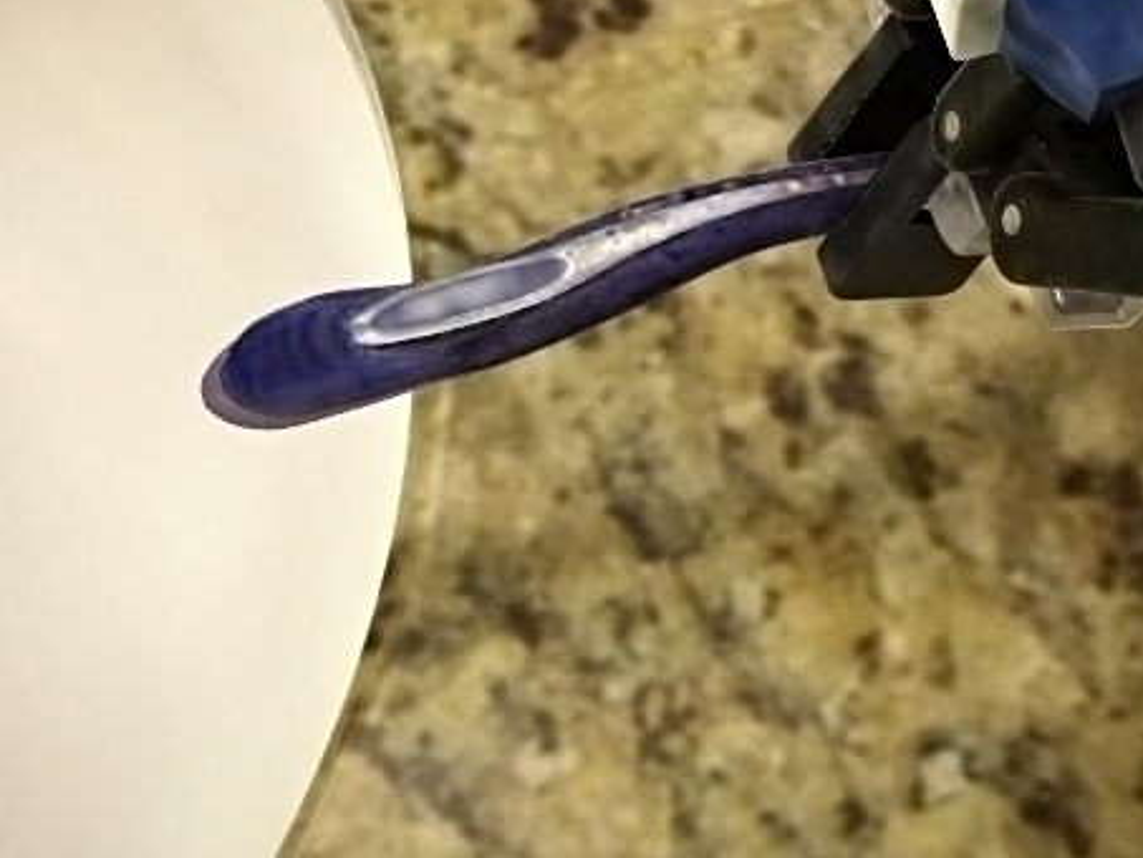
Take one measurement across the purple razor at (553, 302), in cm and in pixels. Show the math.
Actual size: about 1.4 cm
Edge pixels: (536, 242), (565, 340)
Apparent size = sqrt((565 - 536)^2 + (340 - 242)^2) = 102 px
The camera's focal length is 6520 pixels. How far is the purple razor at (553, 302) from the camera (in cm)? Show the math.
Depth = focal length * actual size / apparent size = 6520 * 1.4 / 102 = 89.5 cm
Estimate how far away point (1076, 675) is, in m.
0.92
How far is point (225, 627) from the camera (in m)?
1.03
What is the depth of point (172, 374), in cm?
106.1
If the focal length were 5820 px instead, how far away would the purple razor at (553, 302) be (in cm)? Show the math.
Depth = focal length * actual size / apparent size = 5820 * 1.4 / 102 = 79.9 cm
